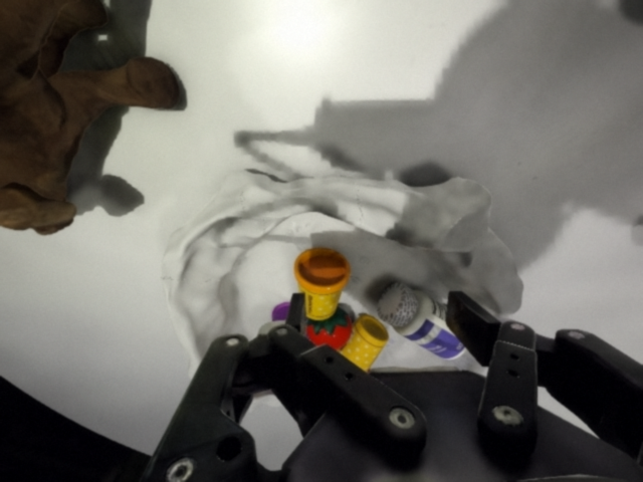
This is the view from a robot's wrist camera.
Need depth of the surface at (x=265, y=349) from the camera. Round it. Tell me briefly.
Estimated at 11cm.
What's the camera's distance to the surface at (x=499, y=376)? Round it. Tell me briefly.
Roughly 8cm.
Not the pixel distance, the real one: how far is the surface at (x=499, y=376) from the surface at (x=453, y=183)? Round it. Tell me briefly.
~16cm
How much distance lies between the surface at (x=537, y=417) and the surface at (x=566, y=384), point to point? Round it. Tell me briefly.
It comes to 6cm.
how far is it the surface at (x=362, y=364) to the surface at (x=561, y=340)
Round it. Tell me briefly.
I'd say 21cm.
